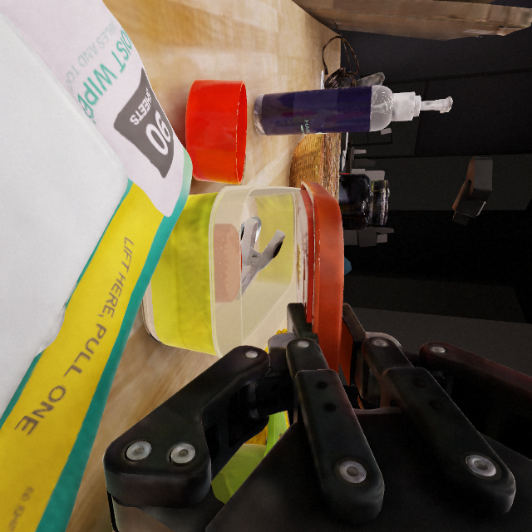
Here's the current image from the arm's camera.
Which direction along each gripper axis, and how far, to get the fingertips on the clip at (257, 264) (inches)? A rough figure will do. left 1, down 1, forward 7
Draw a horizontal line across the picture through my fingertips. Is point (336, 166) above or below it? above
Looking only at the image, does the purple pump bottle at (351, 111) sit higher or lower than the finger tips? higher
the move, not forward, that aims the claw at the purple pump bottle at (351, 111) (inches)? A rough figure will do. right 3, up 5
